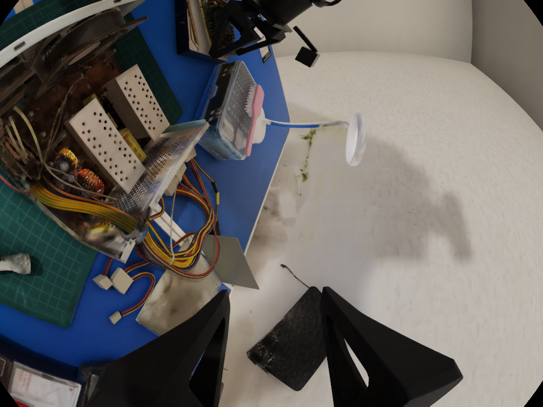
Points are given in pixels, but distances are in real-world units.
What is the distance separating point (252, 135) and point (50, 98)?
0.276m

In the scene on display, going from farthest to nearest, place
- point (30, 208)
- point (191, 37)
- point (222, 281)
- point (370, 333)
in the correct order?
point (222, 281) > point (191, 37) > point (30, 208) > point (370, 333)

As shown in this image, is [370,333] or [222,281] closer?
[370,333]

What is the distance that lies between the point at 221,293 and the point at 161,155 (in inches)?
5.78

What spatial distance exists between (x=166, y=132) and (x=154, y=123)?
5.0cm

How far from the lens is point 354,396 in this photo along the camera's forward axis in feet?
0.212

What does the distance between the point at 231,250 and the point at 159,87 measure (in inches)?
9.34

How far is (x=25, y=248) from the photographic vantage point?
0.093m

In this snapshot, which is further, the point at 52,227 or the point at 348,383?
the point at 52,227

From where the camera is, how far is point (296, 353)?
0.464 m

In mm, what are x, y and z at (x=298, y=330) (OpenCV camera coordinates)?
(68, 324, 502)

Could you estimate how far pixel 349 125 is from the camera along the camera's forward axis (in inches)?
16.45

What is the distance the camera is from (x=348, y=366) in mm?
76

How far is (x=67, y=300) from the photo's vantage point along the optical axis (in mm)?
125

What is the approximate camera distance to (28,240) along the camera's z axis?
0.317 feet

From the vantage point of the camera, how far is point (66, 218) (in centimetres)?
12.8

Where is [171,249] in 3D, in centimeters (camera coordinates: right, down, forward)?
(-9.5, 4.4, 19.6)
